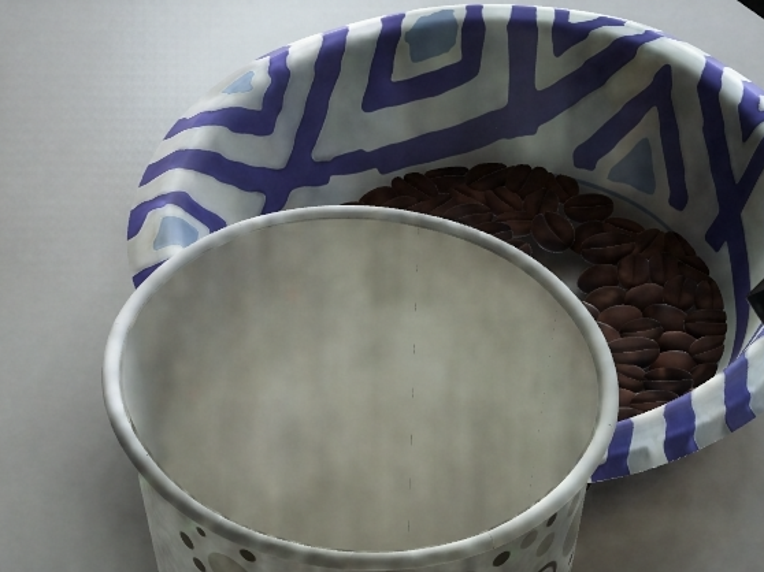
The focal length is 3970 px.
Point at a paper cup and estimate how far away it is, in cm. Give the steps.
Pixel: (333, 524)
Edges: (142, 496), (584, 496)
Apparent size = 584 - 142 = 442 px
Actual size ≈ 7.7 cm
Distance = focal length × actual size / apparent size = 3970 × 7.7 / 442 = 69.2 cm
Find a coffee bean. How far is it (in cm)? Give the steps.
Pixel: (655, 257)
Edges: (582, 256), (692, 249)
Apparent size = √((692 - 582)² + (256 - 249)²) = 110 px
Actual size ≈ 2.4 cm
Distance = focal length × actual size / apparent size = 3970 × 2.4 / 110 = 86.6 cm
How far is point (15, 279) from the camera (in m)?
0.87
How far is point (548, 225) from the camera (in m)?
0.88
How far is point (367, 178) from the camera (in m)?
0.88
